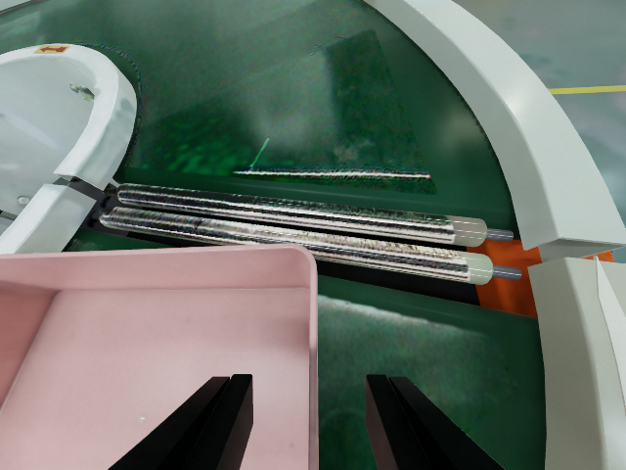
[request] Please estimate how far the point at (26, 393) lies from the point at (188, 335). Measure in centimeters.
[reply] 15.6 cm or so.
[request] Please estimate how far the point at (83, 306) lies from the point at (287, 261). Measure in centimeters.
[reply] 24.8 cm or so.
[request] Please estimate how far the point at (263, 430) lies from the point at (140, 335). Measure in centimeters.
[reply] 14.6 cm or so.
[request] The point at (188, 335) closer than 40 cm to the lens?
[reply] yes
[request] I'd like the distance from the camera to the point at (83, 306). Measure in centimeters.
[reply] I'd estimate 21.2 cm.
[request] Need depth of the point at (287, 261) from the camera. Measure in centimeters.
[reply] Close to 12.9 cm.
